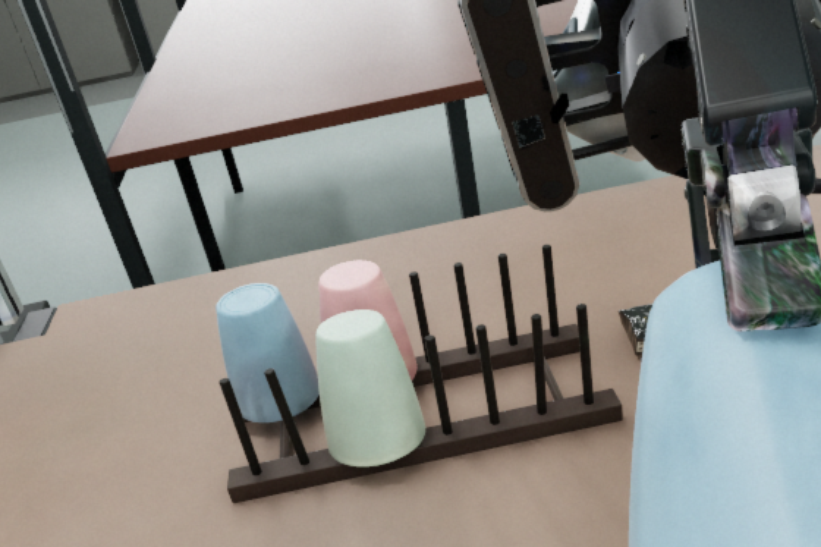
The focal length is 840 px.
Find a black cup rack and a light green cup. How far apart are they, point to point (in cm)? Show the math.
Black cup rack: at (261, 481), depth ≈ 66.5 cm
Light green cup: at (373, 382), depth ≈ 62.9 cm
Gap across the image ≈ 12.1 cm
Depth gap = 66.5 − 62.9 = 3.6 cm
Distance = √(gap across the image² + depth gap²) = √(12.1² + 3.6²) = 12.6 cm
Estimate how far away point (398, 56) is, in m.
1.836
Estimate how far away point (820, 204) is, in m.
0.945
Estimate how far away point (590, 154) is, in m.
0.396
